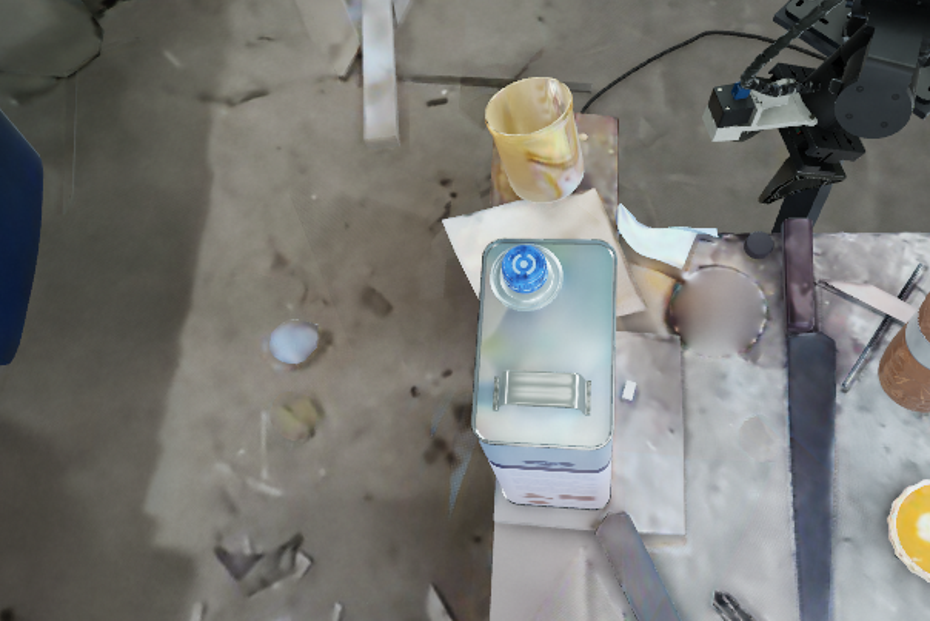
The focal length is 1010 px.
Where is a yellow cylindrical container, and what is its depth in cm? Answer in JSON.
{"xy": [541, 113], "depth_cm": 116.4}
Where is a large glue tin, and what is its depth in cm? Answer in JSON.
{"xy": [542, 449], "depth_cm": 81.3}
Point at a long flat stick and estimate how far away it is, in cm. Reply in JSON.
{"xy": [890, 301], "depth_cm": 107.4}
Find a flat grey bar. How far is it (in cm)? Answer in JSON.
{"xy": [644, 586], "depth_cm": 101.8}
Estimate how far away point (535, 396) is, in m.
0.80
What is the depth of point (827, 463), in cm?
103.2
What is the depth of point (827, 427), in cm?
104.3
